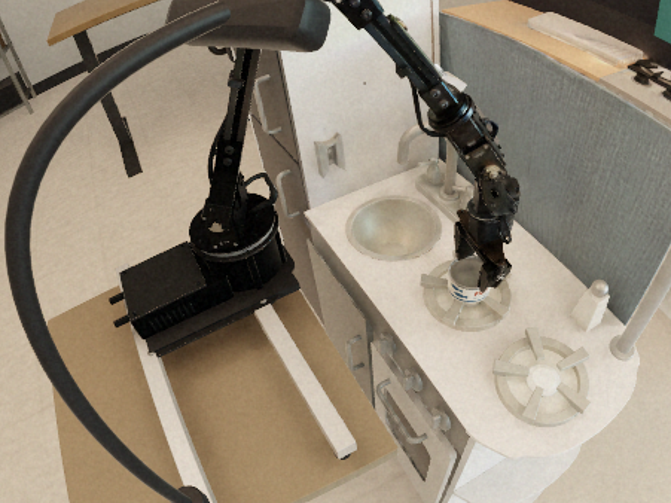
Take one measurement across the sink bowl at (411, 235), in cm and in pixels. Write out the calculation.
Actual size ≈ 16.2 cm
Opposite edges: (345, 228), (441, 228)
Size in the image = 441 - 345 = 96 px
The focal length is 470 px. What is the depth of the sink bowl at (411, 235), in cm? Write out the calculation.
Depth = focal length * actual size / size in the image = 470 * 16.2 / 96 = 79.3 cm
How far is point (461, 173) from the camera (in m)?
0.821
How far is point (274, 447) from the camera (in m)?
0.465
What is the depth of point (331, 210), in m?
0.815
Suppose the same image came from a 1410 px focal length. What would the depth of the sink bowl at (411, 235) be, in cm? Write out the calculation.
Depth = focal length * actual size / size in the image = 1410 * 16.2 / 96 = 237.9 cm
